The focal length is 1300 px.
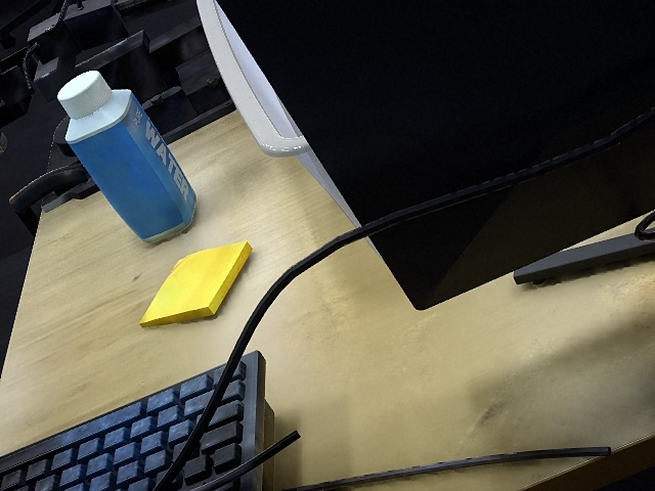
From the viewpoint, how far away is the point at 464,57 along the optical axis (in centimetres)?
58.9

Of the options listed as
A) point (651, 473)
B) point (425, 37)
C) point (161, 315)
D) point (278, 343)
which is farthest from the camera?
point (651, 473)

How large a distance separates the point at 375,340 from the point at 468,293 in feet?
0.226

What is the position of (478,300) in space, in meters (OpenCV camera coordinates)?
(0.098, 0.036, 0.845)

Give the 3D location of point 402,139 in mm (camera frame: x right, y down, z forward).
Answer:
(37, -52, 635)

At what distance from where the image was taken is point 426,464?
0.739m

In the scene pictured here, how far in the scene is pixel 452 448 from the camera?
29.40 inches

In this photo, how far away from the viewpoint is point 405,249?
2.285 feet

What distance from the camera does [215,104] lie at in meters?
1.273

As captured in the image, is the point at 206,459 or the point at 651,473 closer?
the point at 206,459

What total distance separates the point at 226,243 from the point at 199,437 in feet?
1.282

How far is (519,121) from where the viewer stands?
2.016ft

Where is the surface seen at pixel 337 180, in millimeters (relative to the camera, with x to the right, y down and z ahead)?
(5, -33, 662)

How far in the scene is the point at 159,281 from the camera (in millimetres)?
1068

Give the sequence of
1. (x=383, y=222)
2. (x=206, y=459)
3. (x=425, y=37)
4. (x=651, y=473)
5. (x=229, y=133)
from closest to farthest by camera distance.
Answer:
(x=425, y=37) → (x=383, y=222) → (x=206, y=459) → (x=229, y=133) → (x=651, y=473)

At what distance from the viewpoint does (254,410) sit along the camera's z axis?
2.497 ft

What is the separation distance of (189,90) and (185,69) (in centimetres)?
6.0

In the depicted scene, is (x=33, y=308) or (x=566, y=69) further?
(x=33, y=308)

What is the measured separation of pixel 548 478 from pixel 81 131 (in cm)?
53.1

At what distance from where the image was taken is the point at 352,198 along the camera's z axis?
0.671 metres

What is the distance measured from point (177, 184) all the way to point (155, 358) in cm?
18.8

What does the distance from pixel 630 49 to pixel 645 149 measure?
78mm

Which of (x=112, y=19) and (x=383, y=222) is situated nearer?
(x=383, y=222)
